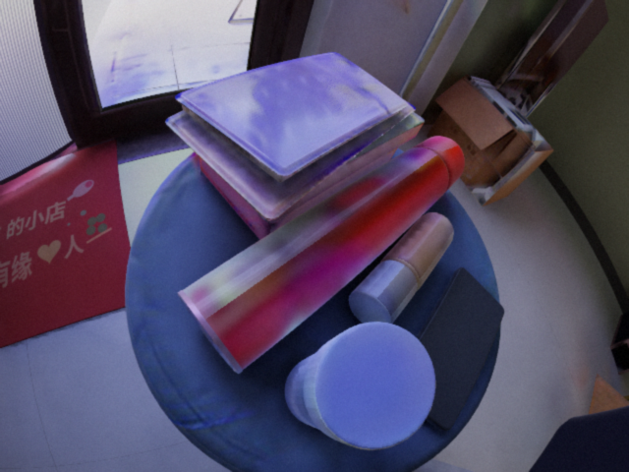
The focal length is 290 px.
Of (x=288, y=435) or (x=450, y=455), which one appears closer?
(x=288, y=435)

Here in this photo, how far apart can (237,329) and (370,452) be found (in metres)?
0.12

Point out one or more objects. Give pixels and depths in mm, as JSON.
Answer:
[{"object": "flat black case", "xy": [466, 344], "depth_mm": 193}, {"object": "long red container", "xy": [296, 278], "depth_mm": 143}, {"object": "pink purple box", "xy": [273, 201], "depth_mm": 144}]

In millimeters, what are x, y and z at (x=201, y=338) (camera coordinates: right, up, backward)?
(-69, -63, -163)

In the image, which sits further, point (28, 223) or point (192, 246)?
point (28, 223)

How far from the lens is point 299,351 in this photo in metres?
0.17

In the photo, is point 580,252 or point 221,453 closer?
point 221,453

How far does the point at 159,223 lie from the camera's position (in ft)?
0.64

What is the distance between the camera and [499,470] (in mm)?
534

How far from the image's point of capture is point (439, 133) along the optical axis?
3.752ft

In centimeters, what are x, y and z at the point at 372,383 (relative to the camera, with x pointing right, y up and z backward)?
(2.1, -5.3, -9.4)

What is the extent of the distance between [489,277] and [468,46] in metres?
1.13

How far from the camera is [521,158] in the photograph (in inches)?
32.57

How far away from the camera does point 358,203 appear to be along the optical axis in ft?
0.58

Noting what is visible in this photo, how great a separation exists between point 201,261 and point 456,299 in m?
0.20

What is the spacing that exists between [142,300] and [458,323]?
22.9cm

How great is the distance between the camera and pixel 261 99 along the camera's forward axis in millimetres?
168

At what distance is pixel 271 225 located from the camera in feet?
0.61
